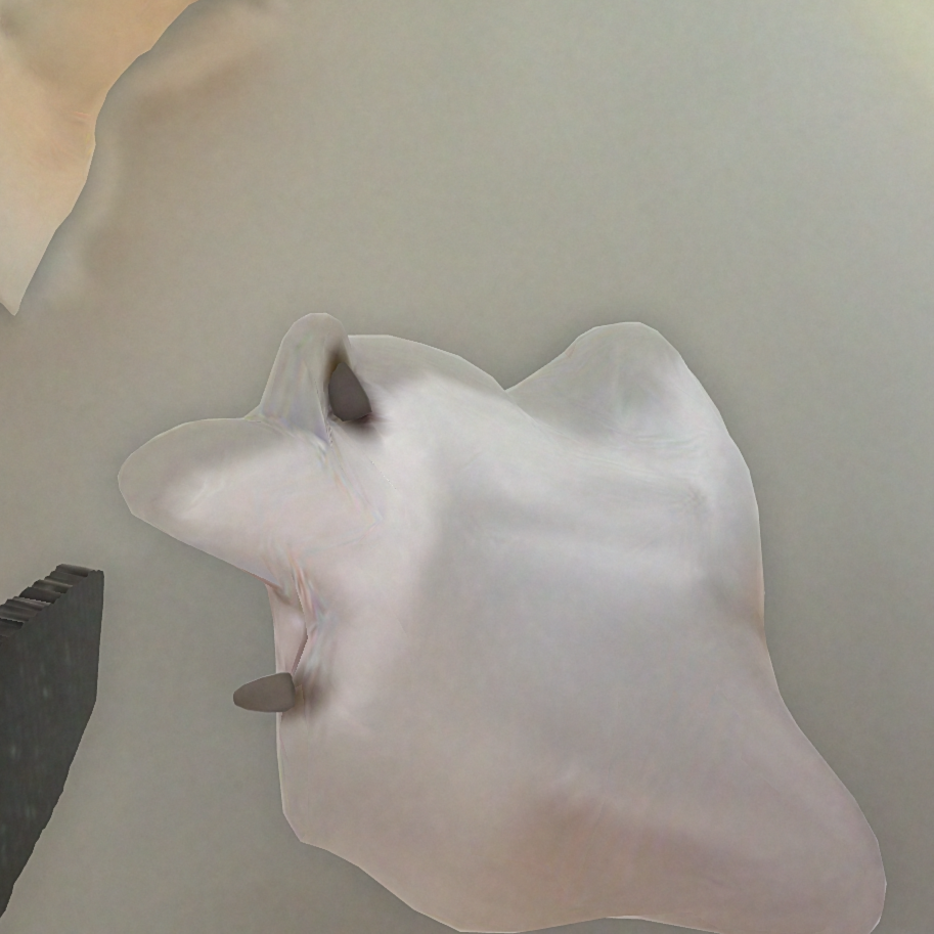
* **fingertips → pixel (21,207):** 8 cm
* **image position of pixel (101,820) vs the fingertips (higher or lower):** Lower
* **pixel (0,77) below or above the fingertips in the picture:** Above
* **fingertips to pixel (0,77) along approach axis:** 4 cm
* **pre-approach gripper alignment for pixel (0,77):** Left by 6 cm, up by 5 cm
